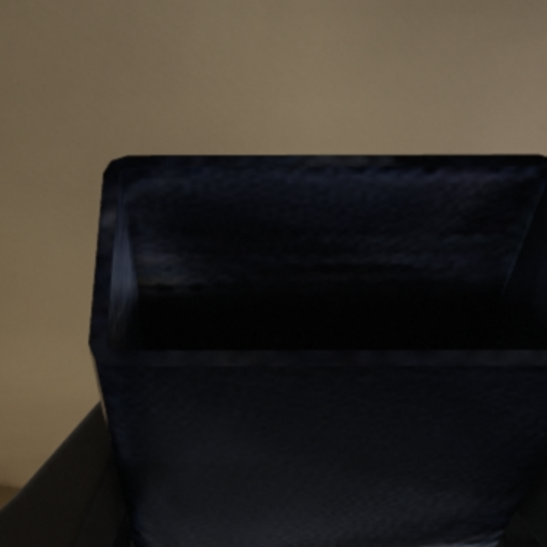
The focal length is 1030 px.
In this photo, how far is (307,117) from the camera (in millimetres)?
164

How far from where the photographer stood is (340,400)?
0.286 feet

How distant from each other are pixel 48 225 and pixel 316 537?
94 millimetres

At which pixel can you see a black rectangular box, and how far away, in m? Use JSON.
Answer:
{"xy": [439, 356], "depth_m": 0.084}

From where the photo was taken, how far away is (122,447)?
0.09 metres

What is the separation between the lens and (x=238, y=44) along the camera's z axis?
0.500ft

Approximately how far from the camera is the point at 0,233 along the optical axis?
18.6cm

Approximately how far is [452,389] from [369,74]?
0.267 feet

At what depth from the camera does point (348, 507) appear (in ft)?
0.34

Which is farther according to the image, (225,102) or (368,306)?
(225,102)

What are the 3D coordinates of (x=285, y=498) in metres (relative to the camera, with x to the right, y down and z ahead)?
(0.001, 0.023, 0.103)

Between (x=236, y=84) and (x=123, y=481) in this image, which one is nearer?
(x=123, y=481)

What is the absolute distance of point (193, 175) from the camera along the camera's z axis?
0.10m

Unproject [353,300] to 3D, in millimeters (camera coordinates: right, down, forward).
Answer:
(9, 3, 113)

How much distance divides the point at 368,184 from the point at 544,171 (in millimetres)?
16

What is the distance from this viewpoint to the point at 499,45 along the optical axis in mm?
153

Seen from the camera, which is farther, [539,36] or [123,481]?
[539,36]

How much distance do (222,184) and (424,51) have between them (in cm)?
6.7
